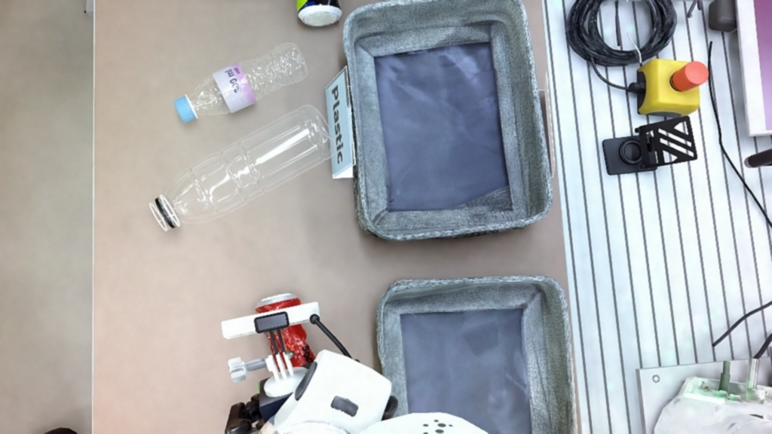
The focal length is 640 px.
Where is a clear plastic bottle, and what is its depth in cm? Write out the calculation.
Location: (253, 158)
Edges: (155, 218), (328, 125)
Size in pixels = √((328 - 155)² + (218 - 125)²) = 196 px
Physical size ≈ 23.1 cm
Distance from the camera = focal length × physical size / size in pixels = 640 × 23.1 / 196 = 75.4 cm
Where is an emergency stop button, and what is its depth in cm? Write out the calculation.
Location: (667, 84)
Edges: (666, 116), (669, 59)
Size in pixels = √((669 - 666)² + (116 - 59)²) = 57 px
Physical size ≈ 9.1 cm
Distance from the camera = focal length × physical size / size in pixels = 640 × 9.1 / 57 = 102.2 cm
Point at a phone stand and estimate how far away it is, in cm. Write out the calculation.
Location: (634, 154)
Edges: (604, 157), (693, 137)
Size in pixels = √((693 - 604)² + (157 - 137)²) = 91 px
Physical size ≈ 14.2 cm
Distance from the camera = focal length × physical size / size in pixels = 640 × 14.2 / 91 = 99.9 cm
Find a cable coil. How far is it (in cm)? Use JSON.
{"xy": [605, 55], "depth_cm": 102.3}
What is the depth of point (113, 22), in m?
0.83
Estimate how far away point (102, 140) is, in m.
0.81
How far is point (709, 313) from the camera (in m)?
1.01
